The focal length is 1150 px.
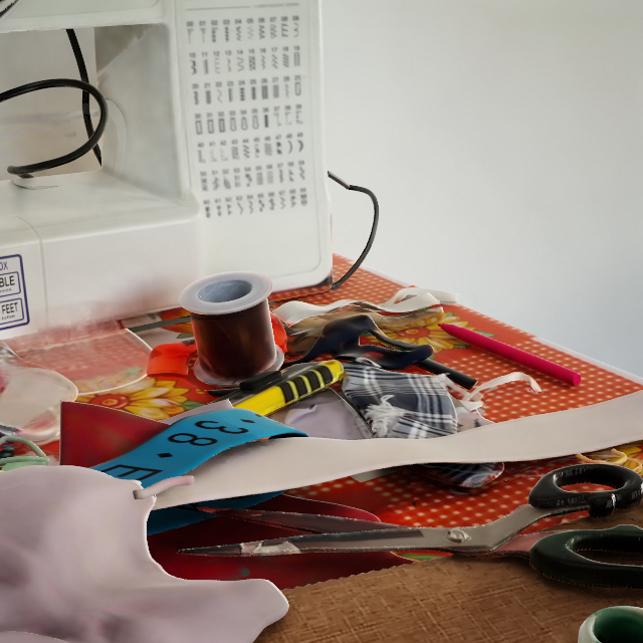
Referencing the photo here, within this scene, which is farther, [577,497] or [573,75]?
[573,75]

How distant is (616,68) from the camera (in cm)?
135.0

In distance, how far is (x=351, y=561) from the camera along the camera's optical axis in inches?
20.88

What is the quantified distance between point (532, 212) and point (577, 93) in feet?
0.476

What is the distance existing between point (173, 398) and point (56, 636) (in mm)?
309

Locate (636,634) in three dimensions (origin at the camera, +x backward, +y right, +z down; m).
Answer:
(-0.284, 0.078, 0.078)

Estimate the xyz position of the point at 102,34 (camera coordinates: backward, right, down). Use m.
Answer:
(-0.875, -0.167, -0.219)

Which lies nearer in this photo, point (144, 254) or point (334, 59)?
point (144, 254)

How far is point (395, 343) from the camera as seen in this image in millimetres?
784

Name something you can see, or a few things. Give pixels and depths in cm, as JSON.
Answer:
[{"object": "black handled scissors", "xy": [543, 547], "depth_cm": 49.8}, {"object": "pink marker pen", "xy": [554, 374], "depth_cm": 73.5}, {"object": "brown thread spool", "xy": [237, 322], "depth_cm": 71.2}, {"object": "dark navy strap", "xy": [344, 339], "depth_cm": 77.3}, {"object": "white fabric strip", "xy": [246, 476], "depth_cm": 54.5}]

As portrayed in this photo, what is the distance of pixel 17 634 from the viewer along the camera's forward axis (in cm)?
39.3

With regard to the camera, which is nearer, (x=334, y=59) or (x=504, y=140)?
(x=334, y=59)

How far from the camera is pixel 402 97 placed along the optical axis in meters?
1.194

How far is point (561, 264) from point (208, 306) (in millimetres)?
781

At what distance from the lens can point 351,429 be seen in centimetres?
65.3

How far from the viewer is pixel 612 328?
148.6cm

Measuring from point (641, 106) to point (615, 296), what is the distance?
0.242 metres

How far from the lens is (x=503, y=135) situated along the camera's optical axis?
4.218ft
